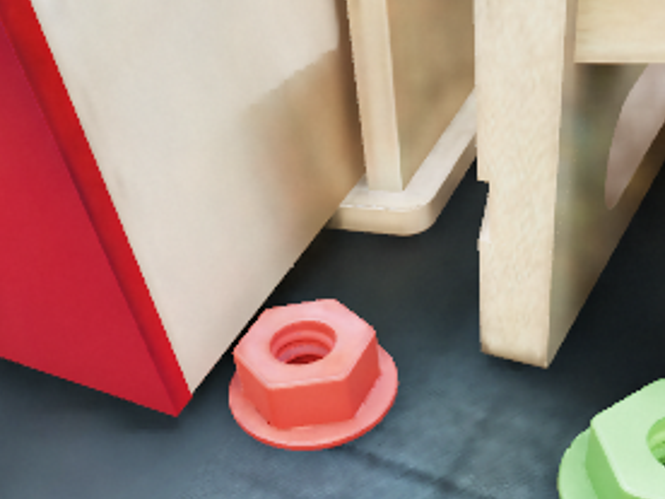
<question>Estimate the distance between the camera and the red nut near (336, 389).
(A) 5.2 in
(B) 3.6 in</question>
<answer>A</answer>
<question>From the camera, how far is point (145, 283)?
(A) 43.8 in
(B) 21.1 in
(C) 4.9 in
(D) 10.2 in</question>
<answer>C</answer>
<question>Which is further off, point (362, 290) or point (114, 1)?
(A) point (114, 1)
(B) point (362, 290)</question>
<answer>B</answer>
